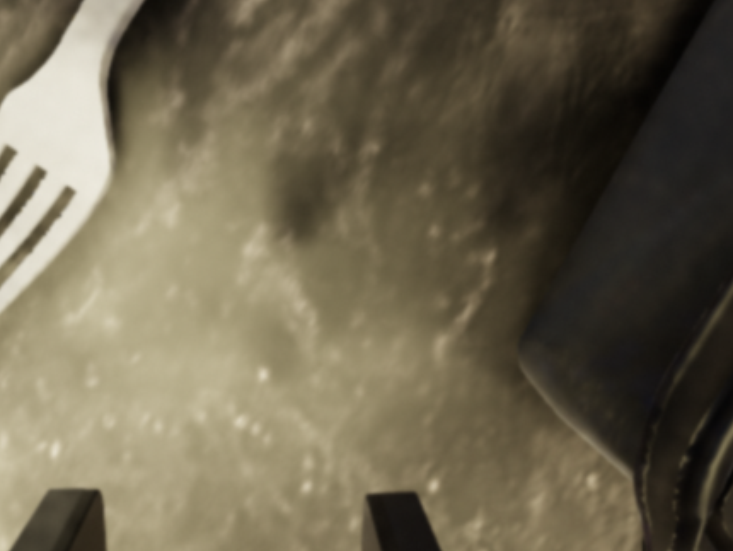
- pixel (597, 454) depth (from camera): 185 mm
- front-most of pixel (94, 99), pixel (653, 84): Pixel (94, 99)
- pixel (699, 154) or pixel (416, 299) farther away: Pixel (416, 299)
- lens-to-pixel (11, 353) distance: 158 mm
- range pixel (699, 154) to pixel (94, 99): 104 mm
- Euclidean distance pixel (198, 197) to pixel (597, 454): 104 mm
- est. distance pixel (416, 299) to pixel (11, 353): 85 mm
